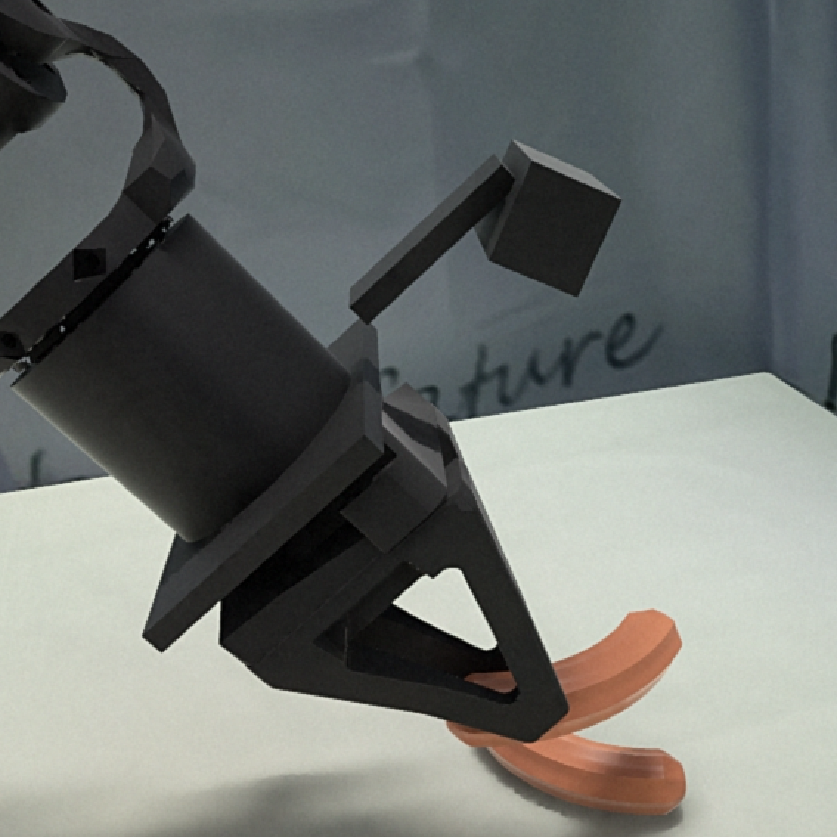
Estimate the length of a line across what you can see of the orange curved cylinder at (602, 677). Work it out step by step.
True size ≈ 1.9 cm
Endpoints: (584, 649), (624, 710)
Size in pixels = √((624 - 584)² + (710 - 649)²) = 73 px
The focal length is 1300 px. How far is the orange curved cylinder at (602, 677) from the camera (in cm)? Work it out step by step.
Depth = focal length · true size / size in pixels = 1300 · 1.9 / 73 = 33.8 cm
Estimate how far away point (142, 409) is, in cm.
28.3
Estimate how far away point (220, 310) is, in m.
0.289
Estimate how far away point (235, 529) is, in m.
0.286
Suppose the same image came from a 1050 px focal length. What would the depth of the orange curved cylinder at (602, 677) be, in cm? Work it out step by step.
Depth = focal length · true size / size in pixels = 1050 · 1.9 / 73 = 27.3 cm
